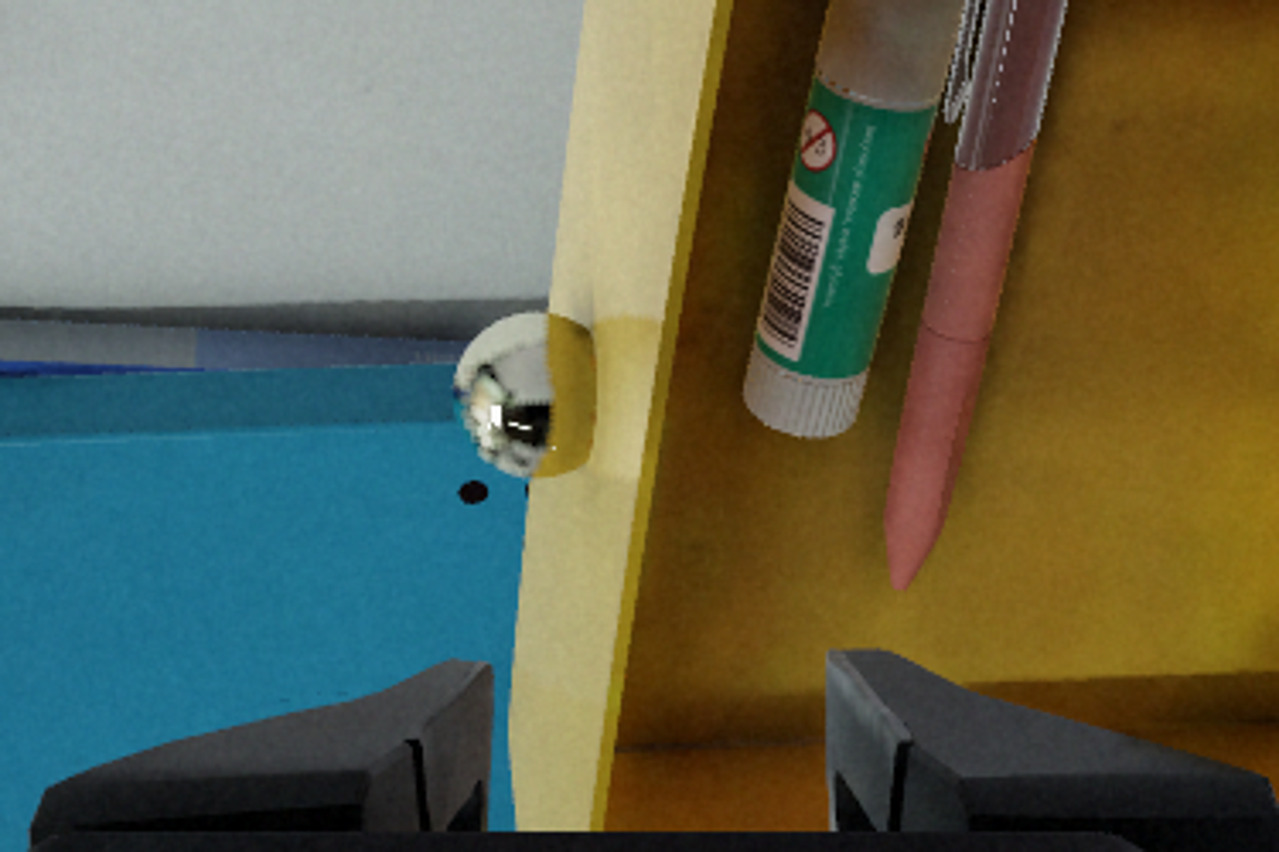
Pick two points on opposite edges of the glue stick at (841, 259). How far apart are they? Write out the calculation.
Physical size ≈ 1.9 cm
Edges: (774, 242), (892, 272)
Apparent size = √((892 - 774)² + (272 - 242)²) = 122 px
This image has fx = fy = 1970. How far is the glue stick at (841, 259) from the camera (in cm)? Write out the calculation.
Depth = focal length × physical size / apparent size = 1970 × 1.9 / 122 = 30.7 cm
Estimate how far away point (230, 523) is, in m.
0.405
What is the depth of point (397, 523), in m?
0.412
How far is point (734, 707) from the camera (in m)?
0.370
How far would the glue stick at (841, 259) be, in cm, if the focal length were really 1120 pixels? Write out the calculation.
Depth = focal length × physical size / apparent size = 1120 × 1.9 / 122 = 17.4 cm
